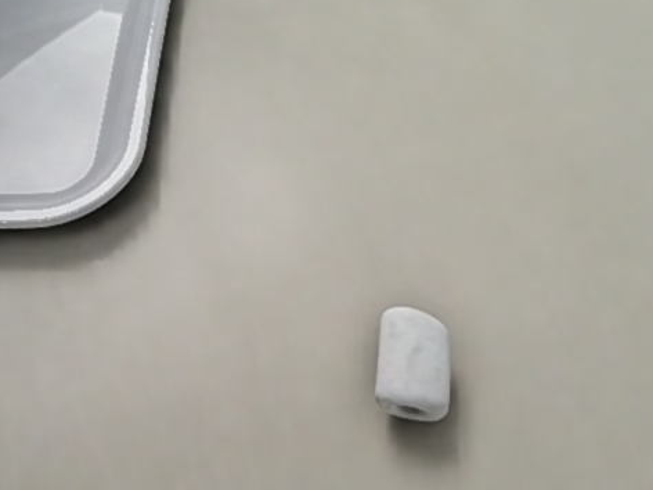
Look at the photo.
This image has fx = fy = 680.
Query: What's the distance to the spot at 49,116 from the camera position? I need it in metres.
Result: 0.220
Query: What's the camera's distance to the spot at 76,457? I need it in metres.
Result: 0.163
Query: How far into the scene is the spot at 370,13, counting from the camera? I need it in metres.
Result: 0.268
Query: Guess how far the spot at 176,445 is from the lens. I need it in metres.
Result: 0.168
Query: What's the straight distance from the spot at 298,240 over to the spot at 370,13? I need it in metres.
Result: 0.116
